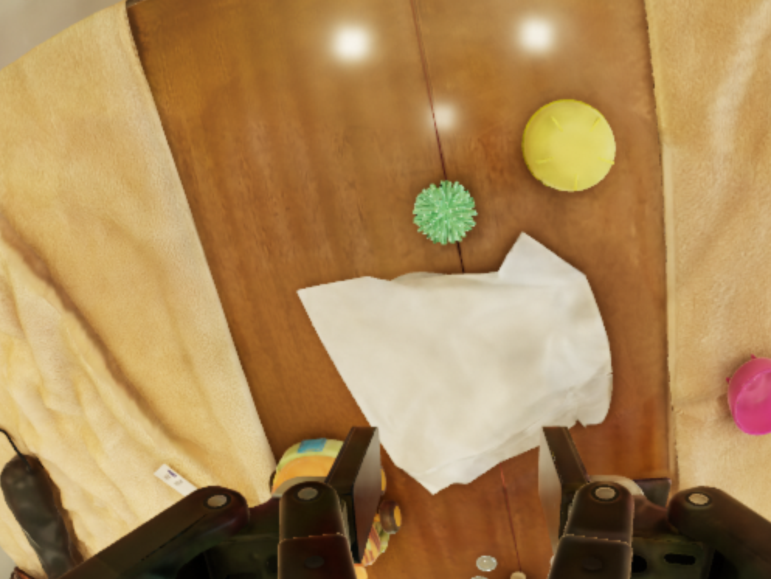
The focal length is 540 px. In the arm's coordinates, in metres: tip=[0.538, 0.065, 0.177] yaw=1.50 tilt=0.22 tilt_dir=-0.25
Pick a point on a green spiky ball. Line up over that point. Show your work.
Green spiky ball: at (439, 211)
Where the gripper would land: (476, 245)
Offset right in the image ~ -0.021 m
Offset up in the image ~ 0.030 m
Image right, in the arm's axes = (cos(yaw), sin(yaw)) = (cos(1.50), sin(1.50)) = (0.071, 0.997)
Image up, in the arm's axes = (-sin(yaw), cos(yaw)) = (-0.997, 0.071)
Move = offset right * image right + offset up * image up = -0.021 * (0.071, 0.997) + 0.030 * (-0.997, 0.071) = (-0.031, -0.019) m
New position = tip + move = (0.538, 0.065) + (-0.031, -0.019) = (0.507, 0.046) m
Length of the move = sqrt((-0.031)**2 + (-0.019)**2) = 0.036 m
Lined up before the move (within 0.02 m)? 0.036 >= 0.02, so no
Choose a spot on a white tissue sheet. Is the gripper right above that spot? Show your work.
White tissue sheet: at (483, 353)
Where the gripper would land: (476, 245)
Offset right in the image ~ 0.005 m
Offset up in the image ~ -0.076 m
Image right, in the arm's axes = (cos(yaw), sin(yaw)) = (cos(1.50), sin(1.50)) = (0.071, 0.997)
Image up, in the arm's axes = (-sin(yaw), cos(yaw)) = (-0.997, 0.071)
Move = offset right * image right + offset up * image up = 0.005 * (0.071, 0.997) + (-0.076) * (-0.997, 0.071) = (0.076, 0.000) m
New position = tip + move = (0.538, 0.065) + (0.076, 0.000) = (0.614, 0.065) m
Length of the move = sqrt(0.076**2 + 0.000**2) = 0.076 m
Lined up (within 0.02 m)? 0.076 >= 0.02, so no
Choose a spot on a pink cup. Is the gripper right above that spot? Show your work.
Pink cup: at (762, 409)
Where the gripper would land: (476, 245)
Offset right in the image ~ 0.230 m
Offset up in the image ~ -0.124 m
Image right, in the arm's axes = (cos(yaw), sin(yaw)) = (cos(1.50), sin(1.50)) = (0.071, 0.997)
Image up, in the arm's axes = (-sin(yaw), cos(yaw)) = (-0.997, 0.071)
Move = offset right * image right + offset up * image up = 0.230 * (0.071, 0.997) + (-0.124) * (-0.997, 0.071) = (0.140, 0.221) m
New position = tip + move = (0.538, 0.065) + (0.140, 0.221) = (0.678, 0.286) m
Length of the move = sqrt(0.140**2 + 0.221**2) = 0.262 m
Lined up (within 0.02 m)? 0.262 >= 0.02, so no
